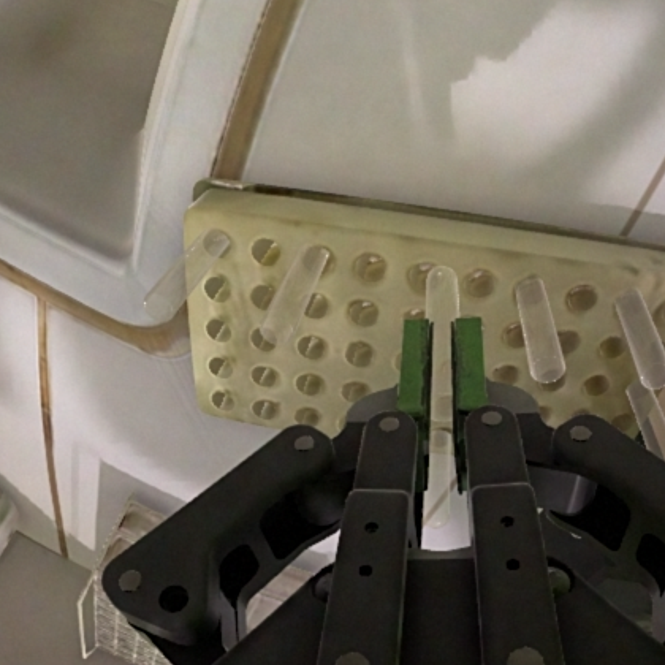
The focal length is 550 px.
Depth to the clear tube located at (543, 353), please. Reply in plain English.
The distance between the camera and the clear tube located at (543, 353) comes out to 159 mm.
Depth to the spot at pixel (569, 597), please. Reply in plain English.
The distance between the camera and the spot at pixel (569, 597) comes out to 81 mm.
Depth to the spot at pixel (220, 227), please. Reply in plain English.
The distance between the camera and the spot at pixel (220, 227) comes out to 213 mm.
